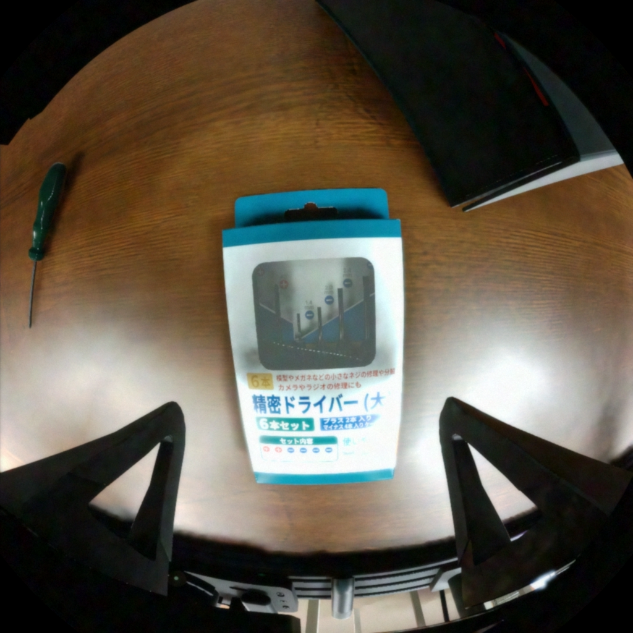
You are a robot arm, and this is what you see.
**Question:** What's the depth to the green handled screwdriver at [50, 184]? (in centimetres)
**Answer:** 10.6 centimeters

**Question:** Which of these is closer to the viewer: point [28, 410] or point [399, 225]?
**Answer:** point [399, 225]

**Question:** What depth does the camera see point [260, 473] at? (in centimetres)
**Answer:** 12.8 centimeters

**Question:** Let me know the depth of point [585, 443]. (in centimetres)
**Answer:** 14.8 centimeters

**Question:** At what distance from the camera does point [25, 408] appear? (in centimetres)
**Answer:** 15.8 centimeters

